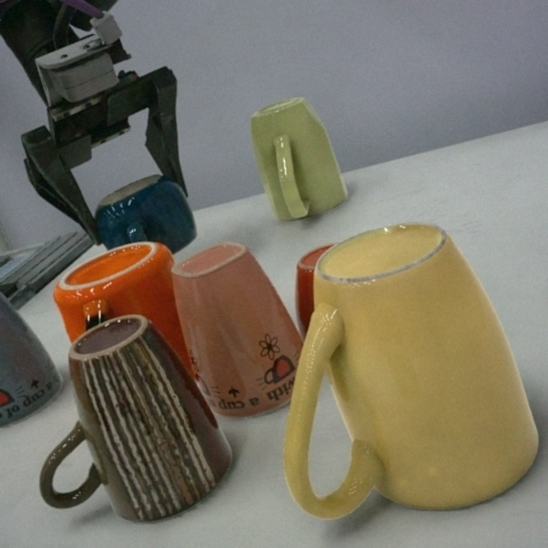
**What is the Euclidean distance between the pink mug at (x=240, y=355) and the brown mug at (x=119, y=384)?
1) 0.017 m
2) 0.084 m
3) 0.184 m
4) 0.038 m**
2

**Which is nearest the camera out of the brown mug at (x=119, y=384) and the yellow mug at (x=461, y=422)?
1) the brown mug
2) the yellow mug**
2

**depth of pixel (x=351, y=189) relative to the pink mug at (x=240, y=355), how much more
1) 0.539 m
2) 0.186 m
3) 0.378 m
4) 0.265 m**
3

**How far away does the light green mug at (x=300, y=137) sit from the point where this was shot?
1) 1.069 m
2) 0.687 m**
2

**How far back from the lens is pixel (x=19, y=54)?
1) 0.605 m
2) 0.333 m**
1

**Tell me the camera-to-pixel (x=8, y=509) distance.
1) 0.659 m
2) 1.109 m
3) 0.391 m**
3

